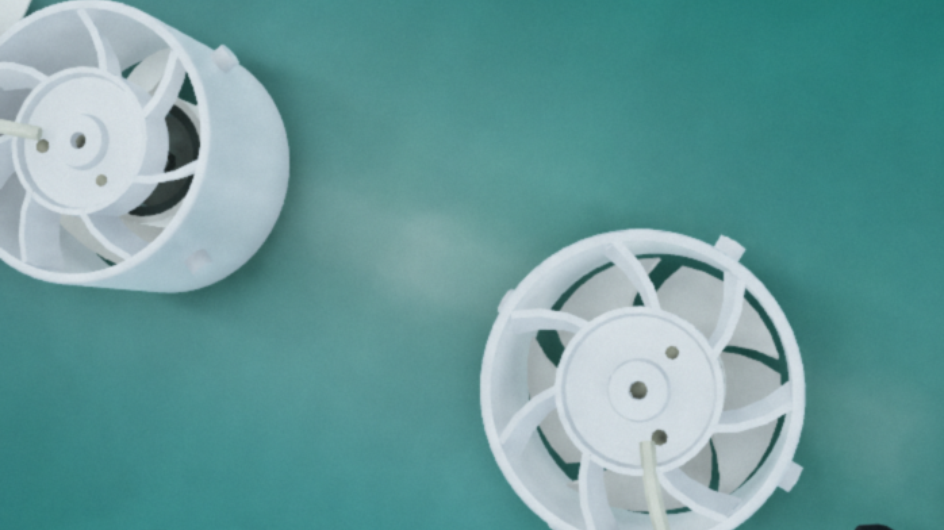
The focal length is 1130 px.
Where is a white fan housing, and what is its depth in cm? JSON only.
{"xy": [91, 161], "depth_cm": 19.6}
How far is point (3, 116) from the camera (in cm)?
21.2
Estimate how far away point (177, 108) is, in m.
0.214
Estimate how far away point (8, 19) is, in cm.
23.2
